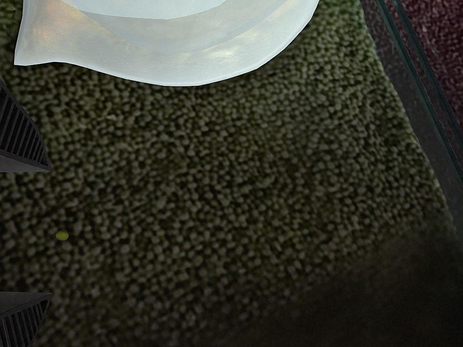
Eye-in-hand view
<question>Shift the hand to face the spot at (245,160): how much over and up or down, in centimetres?</question>
<answer>7 right, then 4 up</answer>
<question>Compute the distance between the fingertips and the spot at (61,228). In centimetres, please. Just the number.</question>
<answer>6</answer>
<question>How far should the end effector advance along its axis to be level with the spot at (65,121), in centimetres? Just the number.</question>
<answer>7</answer>
<question>Up or down in the image to point at the spot at (65,121)?</question>
<answer>up</answer>
<question>From the fingertips, how far forward (along the gripper axis) is the spot at (245,160), in centimetres? Just the number.</question>
<answer>10</answer>
